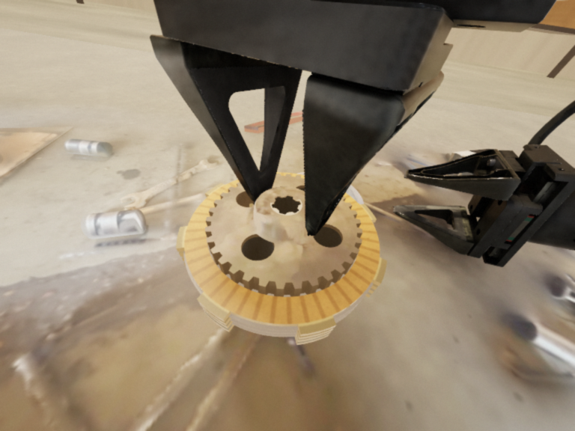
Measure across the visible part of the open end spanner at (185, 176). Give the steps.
True size: about 12.6 cm
Edge pixels: (133, 201), (218, 161)
Size in the image = sqrt((218 - 133)^2 + (201 - 161)^2) = 94 px
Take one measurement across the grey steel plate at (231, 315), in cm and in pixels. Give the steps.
True size: about 2.8 cm
Edge pixels: (231, 318), (294, 330)
Size in the image = sqrt((294 - 231)^2 + (330 - 318)^2) = 64 px
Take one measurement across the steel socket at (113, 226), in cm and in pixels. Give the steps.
True size: about 2.4 cm
Edge pixels: (112, 211), (114, 236)
Size in the image = sqrt((114 - 112)^2 + (236 - 211)^2) = 25 px
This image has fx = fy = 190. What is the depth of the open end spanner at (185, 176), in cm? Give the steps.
Distance from the camera = focal length * true size / size in the image = 190 * 12.6 / 94 = 25.5 cm
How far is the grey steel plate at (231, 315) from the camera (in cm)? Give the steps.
Distance from the camera = focal length * true size / size in the image = 190 * 2.8 / 64 = 8.3 cm
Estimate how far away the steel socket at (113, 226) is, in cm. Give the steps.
Distance from the camera = focal length * true size / size in the image = 190 * 2.4 / 25 = 18.2 cm
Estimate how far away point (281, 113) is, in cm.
9.9
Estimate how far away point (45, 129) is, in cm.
32.1
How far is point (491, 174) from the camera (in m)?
0.160
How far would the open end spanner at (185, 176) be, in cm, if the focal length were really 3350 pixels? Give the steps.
Distance from the camera = focal length * true size / size in the image = 3350 * 12.6 / 94 = 449.0 cm
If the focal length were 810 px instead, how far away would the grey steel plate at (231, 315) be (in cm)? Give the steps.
Distance from the camera = focal length * true size / size in the image = 810 * 2.8 / 64 = 35.4 cm
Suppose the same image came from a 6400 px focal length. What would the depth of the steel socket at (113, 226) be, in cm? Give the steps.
Distance from the camera = focal length * true size / size in the image = 6400 * 2.4 / 25 = 614.4 cm
